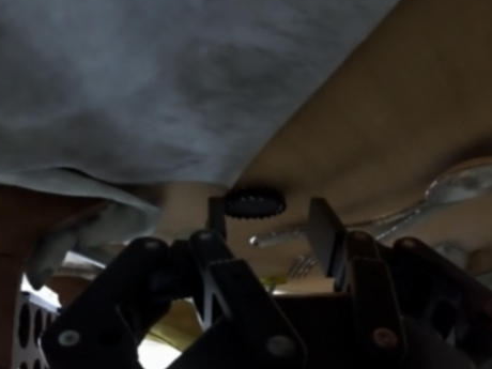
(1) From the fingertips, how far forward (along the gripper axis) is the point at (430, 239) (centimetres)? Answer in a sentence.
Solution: The forward offset of the point at (430, 239) from the gripper's fingertips along the gripper's axis is 8.0cm.
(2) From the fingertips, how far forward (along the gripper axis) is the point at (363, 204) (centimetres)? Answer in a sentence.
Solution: The forward offset of the point at (363, 204) from the gripper's fingertips along the gripper's axis is 2.0cm.
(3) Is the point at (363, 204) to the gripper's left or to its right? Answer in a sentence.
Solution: Horizontally, the point at (363, 204) is offset from the gripper to the right.
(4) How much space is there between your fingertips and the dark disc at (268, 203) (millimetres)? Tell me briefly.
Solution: The dark disc at (268, 203) sits 6mm from the gripper's fingertips.
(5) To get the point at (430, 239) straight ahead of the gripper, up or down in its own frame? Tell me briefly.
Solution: The gripper should go down.
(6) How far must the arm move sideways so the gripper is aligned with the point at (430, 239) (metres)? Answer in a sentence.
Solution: The horizontal offset in the image from the tool tip to the point at (430, 239) is 0.162m to the right.
